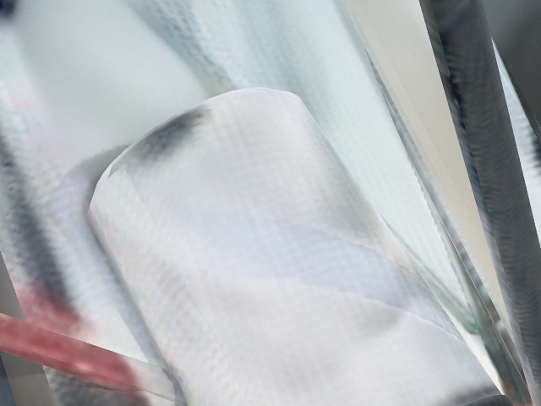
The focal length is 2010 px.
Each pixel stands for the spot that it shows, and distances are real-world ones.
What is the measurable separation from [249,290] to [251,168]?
0.112ft

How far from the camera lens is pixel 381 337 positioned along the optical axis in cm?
52.2

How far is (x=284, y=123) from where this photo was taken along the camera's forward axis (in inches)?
21.67

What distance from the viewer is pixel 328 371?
1.694ft

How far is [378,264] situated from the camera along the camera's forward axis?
21.10 inches

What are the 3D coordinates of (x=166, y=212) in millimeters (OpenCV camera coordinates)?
(-28, 3, 539)

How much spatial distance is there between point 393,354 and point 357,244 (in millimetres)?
34

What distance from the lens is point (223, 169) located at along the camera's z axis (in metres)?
0.537

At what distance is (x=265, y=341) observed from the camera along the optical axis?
0.522 meters

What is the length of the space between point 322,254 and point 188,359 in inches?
1.81

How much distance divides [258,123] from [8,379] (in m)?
0.105

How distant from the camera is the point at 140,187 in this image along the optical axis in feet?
1.782

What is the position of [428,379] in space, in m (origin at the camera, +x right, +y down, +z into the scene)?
(0.041, 0.045, 0.520)

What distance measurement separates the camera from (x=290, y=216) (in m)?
0.533

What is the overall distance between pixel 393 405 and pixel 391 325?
0.023 meters

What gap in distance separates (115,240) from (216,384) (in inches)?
2.07

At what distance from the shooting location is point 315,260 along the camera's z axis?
52.9 centimetres

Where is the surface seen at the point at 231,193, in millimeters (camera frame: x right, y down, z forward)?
(-10, -3, 535)
